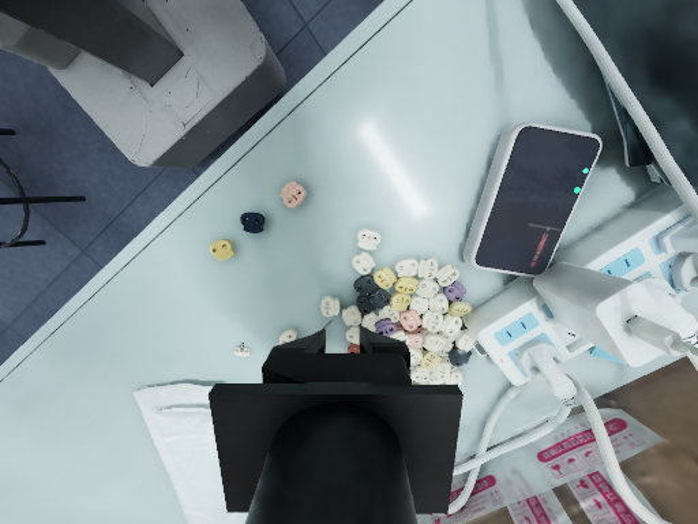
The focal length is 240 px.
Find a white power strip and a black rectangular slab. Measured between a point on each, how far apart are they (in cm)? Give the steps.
White power strip: at (501, 337), depth ≈ 19.6 cm
Black rectangular slab: at (498, 240), depth ≈ 18.1 cm
Offset in the image plane ≈ 7.9 cm
Depth offset = 19.6 - 18.1 = 1.5 cm
Distance = √(offset in the image plane² + depth offset²) = √(7.9² + 1.5²) = 8.0 cm
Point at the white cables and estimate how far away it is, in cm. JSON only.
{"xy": [592, 411], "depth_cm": 16.6}
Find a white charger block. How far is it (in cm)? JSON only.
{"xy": [622, 332], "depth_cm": 13.5}
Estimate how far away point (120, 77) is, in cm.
61.1
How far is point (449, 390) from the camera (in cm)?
9.7
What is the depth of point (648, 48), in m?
0.122
